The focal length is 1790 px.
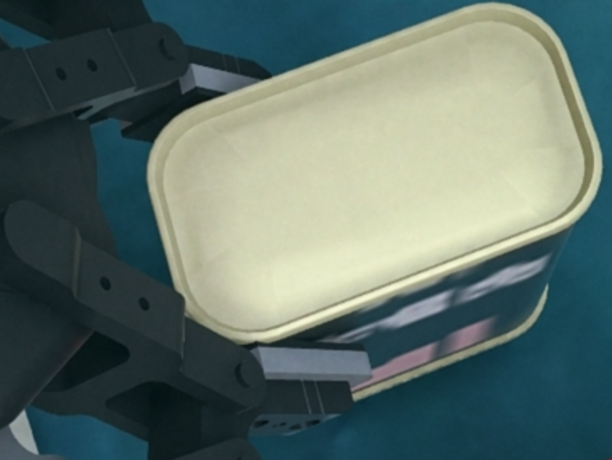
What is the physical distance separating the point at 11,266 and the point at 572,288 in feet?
0.719

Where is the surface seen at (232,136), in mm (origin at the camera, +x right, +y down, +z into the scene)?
(-14, -18, 352)

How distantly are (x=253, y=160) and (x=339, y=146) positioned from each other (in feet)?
0.056

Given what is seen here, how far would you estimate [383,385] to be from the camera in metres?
0.420

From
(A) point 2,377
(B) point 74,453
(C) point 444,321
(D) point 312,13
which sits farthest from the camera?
(D) point 312,13

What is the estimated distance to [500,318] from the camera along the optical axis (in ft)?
1.330

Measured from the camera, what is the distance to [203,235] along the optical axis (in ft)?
1.135

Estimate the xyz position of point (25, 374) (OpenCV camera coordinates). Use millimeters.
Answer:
(-45, 23, 289)

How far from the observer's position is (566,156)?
35.2cm

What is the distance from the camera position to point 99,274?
0.302 meters

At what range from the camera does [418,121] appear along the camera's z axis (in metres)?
0.353

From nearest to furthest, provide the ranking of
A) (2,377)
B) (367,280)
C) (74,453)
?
(2,377) < (367,280) < (74,453)

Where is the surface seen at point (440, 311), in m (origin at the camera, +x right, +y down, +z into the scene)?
(0.028, 0.017, 0.376)

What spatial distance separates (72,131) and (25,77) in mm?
20

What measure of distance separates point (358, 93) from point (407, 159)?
0.017 meters

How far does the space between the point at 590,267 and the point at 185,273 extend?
0.162 m

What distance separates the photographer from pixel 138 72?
1.112ft

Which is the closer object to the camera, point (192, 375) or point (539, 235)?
point (192, 375)

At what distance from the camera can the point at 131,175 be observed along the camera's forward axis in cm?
48.1

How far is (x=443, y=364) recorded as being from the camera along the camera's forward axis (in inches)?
16.62

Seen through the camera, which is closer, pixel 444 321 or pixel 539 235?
pixel 539 235

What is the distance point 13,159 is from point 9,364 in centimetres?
3.9

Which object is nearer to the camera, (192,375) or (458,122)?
(192,375)
